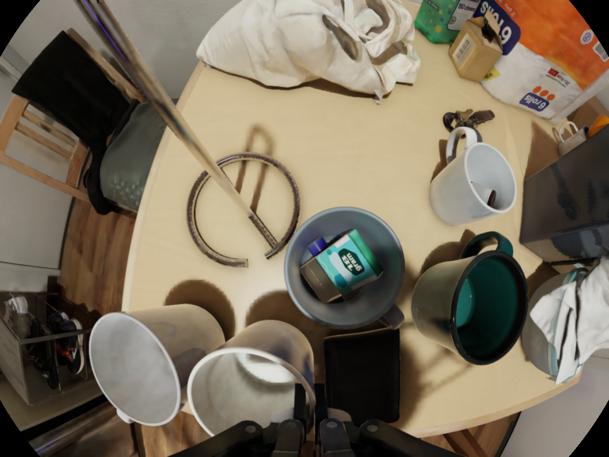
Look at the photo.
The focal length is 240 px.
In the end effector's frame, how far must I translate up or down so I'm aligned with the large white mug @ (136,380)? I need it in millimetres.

27 mm down

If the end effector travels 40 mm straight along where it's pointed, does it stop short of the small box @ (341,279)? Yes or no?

yes

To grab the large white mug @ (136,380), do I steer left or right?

left

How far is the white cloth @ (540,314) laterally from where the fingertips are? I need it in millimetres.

281 mm to the right

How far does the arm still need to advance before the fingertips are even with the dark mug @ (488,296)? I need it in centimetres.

7.5 cm

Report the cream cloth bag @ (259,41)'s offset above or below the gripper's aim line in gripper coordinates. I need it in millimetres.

332 mm up

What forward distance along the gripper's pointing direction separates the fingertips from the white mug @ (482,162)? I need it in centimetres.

7.7 cm

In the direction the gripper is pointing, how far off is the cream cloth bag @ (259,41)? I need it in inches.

2.8 in

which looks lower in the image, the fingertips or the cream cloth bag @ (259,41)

the fingertips

